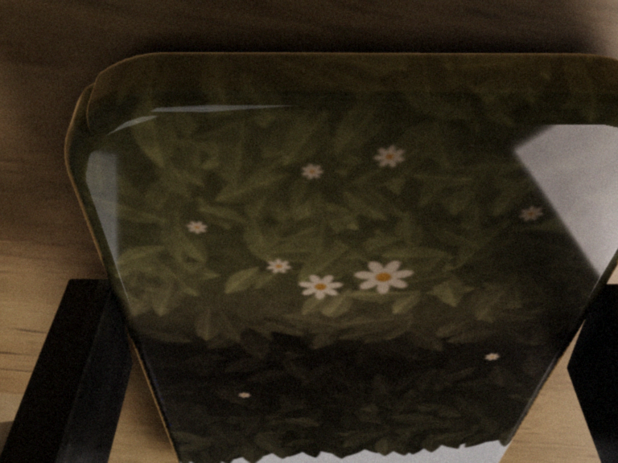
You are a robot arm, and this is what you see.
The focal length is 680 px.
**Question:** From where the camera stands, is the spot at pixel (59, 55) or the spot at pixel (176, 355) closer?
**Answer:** spot at pixel (59, 55)

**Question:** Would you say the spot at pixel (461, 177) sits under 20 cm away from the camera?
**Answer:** yes

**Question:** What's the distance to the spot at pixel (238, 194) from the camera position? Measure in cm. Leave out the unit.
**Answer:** 8.4

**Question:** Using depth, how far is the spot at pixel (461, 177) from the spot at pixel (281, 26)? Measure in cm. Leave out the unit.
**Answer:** 2.9

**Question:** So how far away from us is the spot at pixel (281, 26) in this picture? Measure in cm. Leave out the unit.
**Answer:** 8.5

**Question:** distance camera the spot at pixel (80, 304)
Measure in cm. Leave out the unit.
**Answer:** 10.0

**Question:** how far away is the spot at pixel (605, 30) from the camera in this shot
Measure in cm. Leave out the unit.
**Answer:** 8.5

